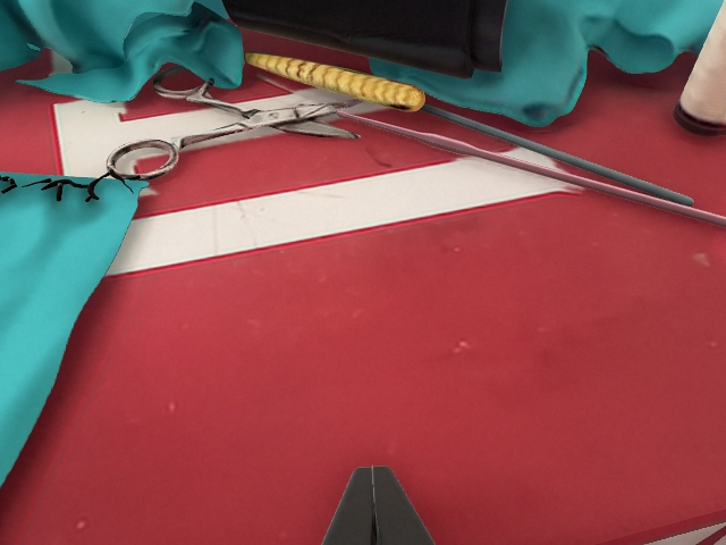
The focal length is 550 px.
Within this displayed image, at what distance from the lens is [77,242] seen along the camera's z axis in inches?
6.43

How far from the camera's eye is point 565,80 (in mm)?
185

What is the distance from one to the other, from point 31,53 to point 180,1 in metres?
0.076

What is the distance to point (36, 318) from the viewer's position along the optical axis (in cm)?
14.4

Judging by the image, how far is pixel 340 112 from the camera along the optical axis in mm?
199

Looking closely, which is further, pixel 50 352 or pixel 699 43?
pixel 699 43

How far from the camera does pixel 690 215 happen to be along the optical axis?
6.33 inches

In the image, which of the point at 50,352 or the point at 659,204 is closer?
the point at 50,352

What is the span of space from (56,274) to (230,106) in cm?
8.9

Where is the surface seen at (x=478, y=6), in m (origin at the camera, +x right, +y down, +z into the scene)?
(0.035, -0.080, 0.166)

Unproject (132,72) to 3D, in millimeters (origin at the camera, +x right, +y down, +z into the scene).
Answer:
(-91, -79, 220)

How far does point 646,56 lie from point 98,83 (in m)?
0.208

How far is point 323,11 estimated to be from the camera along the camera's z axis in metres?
0.188

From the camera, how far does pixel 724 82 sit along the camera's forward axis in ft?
0.556

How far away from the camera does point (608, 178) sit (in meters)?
0.174

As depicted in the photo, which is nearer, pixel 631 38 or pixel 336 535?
pixel 336 535

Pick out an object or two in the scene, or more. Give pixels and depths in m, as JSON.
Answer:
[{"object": "teal cloth", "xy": [214, 49], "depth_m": 0.216}, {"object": "silver scissors", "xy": [283, 117], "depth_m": 0.199}, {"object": "pink crochet hook", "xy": [689, 210], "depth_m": 0.161}, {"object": "dark grey crochet hook", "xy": [647, 187], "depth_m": 0.168}]

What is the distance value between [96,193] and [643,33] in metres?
0.194
